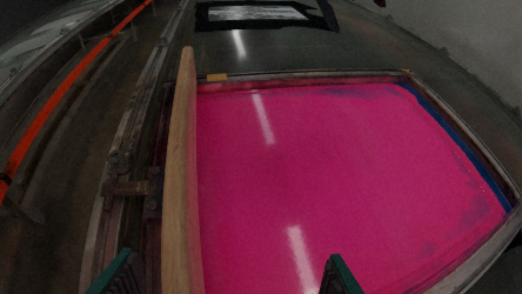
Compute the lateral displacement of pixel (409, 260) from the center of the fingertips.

231 mm right.

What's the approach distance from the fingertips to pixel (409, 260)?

Approx. 128 mm.

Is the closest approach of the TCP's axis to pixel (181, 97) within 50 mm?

No.

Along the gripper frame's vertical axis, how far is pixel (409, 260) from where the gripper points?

143 mm down.

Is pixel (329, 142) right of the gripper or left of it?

Right.

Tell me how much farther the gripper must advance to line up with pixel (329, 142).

Approx. 325 mm.

